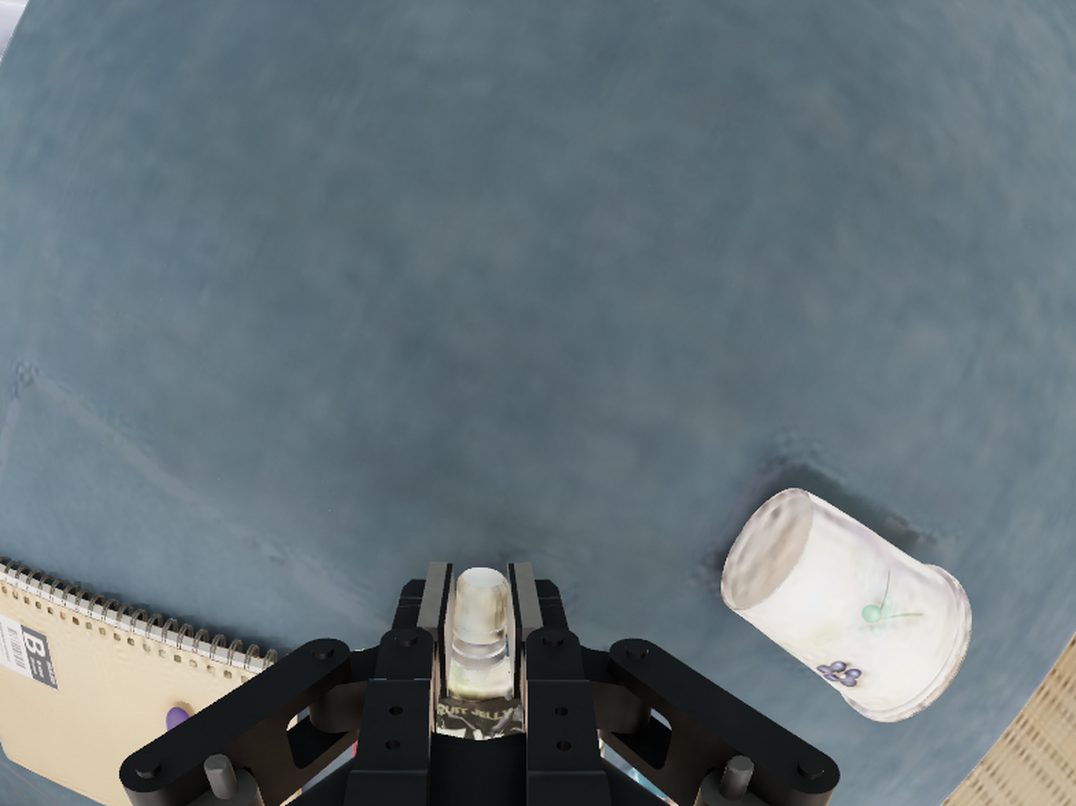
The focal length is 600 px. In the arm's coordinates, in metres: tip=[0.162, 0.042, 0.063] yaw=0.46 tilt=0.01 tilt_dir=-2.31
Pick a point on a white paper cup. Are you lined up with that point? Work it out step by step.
White paper cup: at (783, 564)
Going straight down, the gripper lands at: (480, 597)
Offset right in the picture ~ 0.109 m
Offset up in the picture ~ -0.006 m (as if seen from straight overhead; perspective puts the point's pixel above the landing spot)
Picture right, in the arm's axes = (cos(yaw), sin(yaw)) = (cos(0.46), sin(0.46)) = (0.896, 0.444)
Picture up, in the arm's axes = (-sin(yaw), cos(yaw)) = (-0.444, 0.896)
Move = offset right * picture right + offset up * picture up = 0.109 * (0.896, 0.444) + (-0.006) * (-0.444, 0.896) = (0.100, 0.043) m
Target = tip + move = (0.162, 0.042) + (0.100, 0.043) = (0.262, 0.085) m
Distance to move = sqrt(0.100**2 + 0.043**2) = 0.109 m
Lined up (within 0.02 m)? 0.109 >= 0.02, so no
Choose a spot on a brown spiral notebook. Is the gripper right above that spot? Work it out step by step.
Brown spiral notebook: at (99, 665)
Going straight down, the gripper lands at: (480, 597)
Offset right in the picture ~ -0.189 m
Offset up in the picture ~ -0.079 m
Picture right, in the arm's axes = (cos(yaw), sin(yaw)) = (cos(0.46), sin(0.46)) = (0.896, 0.444)
Picture up, in the arm's axes = (-sin(yaw), cos(yaw)) = (-0.444, 0.896)
Move = offset right * picture right + offset up * picture up = -0.189 * (0.896, 0.444) + (-0.079) * (-0.444, 0.896) = (-0.134, -0.155) m
Target = tip + move = (0.162, 0.042) + (-0.134, -0.155) = (0.028, -0.113) m
Distance to move = sqrt((-0.134)**2 + (-0.155)**2) = 0.205 m
Lined up (within 0.02 m)? 0.205 >= 0.02, so no
